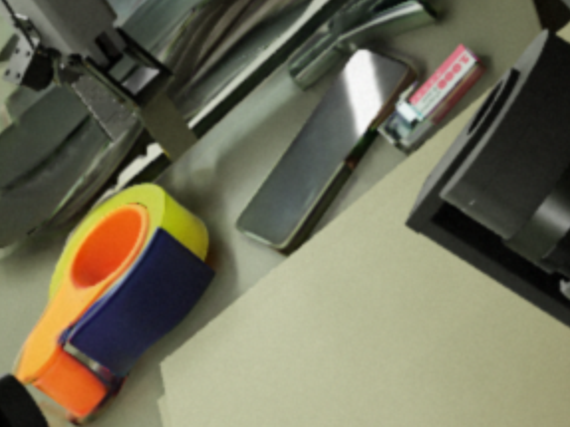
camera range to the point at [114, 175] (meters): 2.51
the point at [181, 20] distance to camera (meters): 2.50
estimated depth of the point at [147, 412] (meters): 2.35
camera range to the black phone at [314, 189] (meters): 2.33
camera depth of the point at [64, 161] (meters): 2.54
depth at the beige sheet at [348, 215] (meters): 2.29
